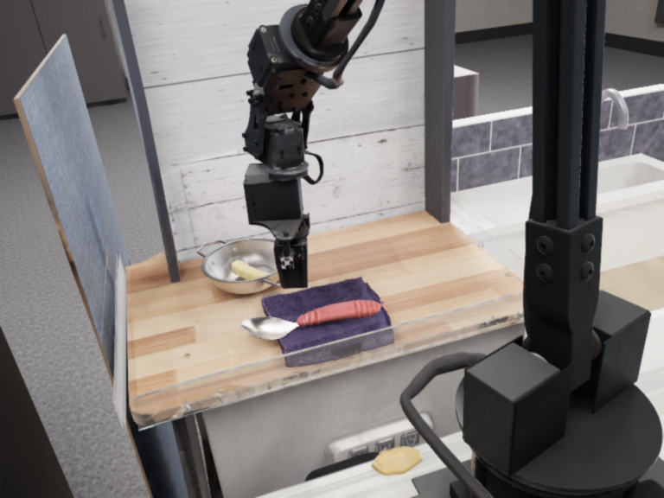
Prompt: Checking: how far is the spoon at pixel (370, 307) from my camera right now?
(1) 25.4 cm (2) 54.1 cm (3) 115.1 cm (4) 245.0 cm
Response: 2

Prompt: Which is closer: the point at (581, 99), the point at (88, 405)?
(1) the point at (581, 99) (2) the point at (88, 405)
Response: 1

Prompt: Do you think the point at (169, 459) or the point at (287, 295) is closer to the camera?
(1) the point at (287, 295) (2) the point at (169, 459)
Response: 1

